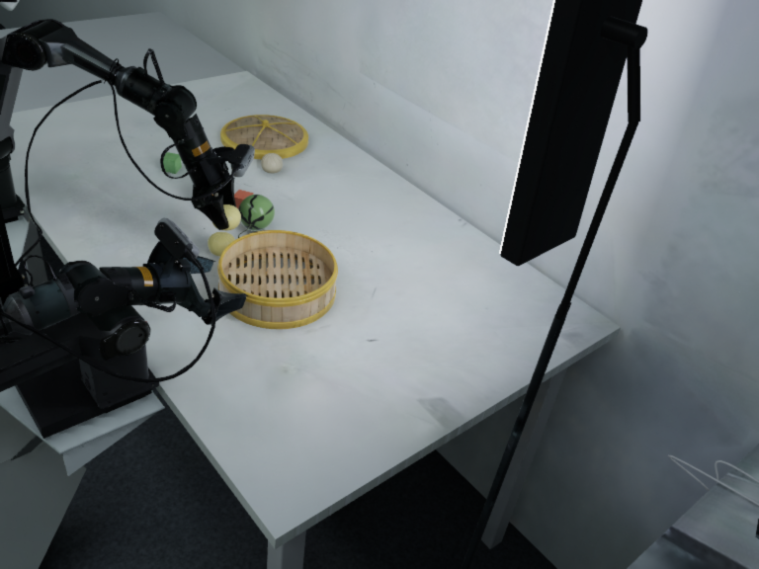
> Between the green toy watermelon at pixel (253, 204) and the steamer basket at pixel (272, 240), how far is it? Use centimetres.
About 10 cm, straight-line.
> If I'm looking through this camera, how far away is the green toy watermelon at pixel (253, 204)? Use centimetres.
147 cm.
> I need the width of the steamer basket. Use centimetres.
Maybe 21 cm.
